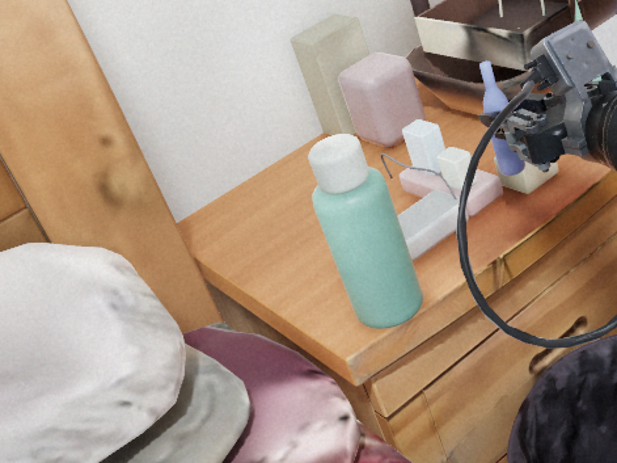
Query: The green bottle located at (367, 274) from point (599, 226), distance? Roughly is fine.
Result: It's about 0.30 m.
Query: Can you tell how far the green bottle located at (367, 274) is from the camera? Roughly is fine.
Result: 0.76 m or so.
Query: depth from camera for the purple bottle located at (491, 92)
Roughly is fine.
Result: Maybe 0.78 m.
